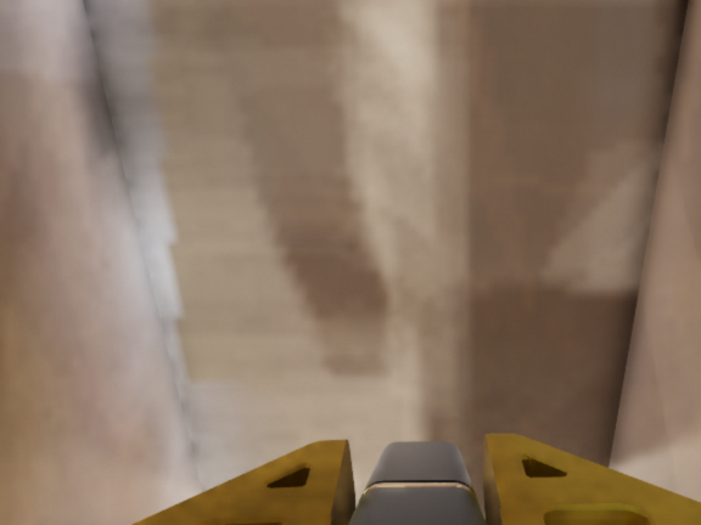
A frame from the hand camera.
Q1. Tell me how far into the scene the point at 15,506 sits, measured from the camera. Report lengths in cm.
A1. 9.7 cm

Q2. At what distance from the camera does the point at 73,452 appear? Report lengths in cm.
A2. 11.3 cm

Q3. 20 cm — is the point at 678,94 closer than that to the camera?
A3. Yes

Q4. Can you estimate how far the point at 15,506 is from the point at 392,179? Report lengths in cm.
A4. 8.0 cm

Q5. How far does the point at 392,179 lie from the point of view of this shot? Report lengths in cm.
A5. 12.8 cm

